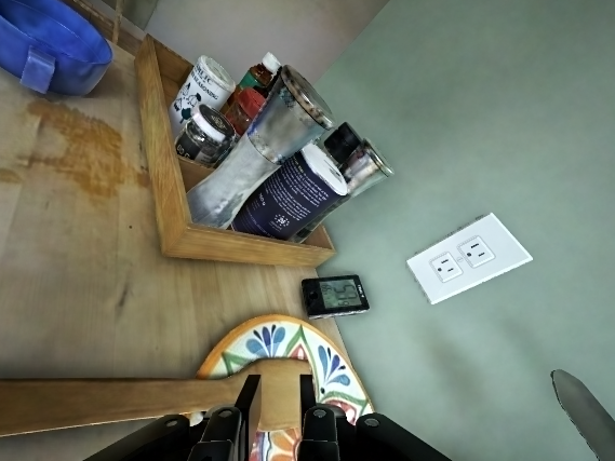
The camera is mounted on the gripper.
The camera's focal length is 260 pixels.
1. camera to the salt grinder located at 213,199 distance pls
~26.7 cm
2. camera to the grey utensil located at 587,406 distance pls
~20.3 cm
3. camera to the point at 303,387 distance pls
~12.7 cm
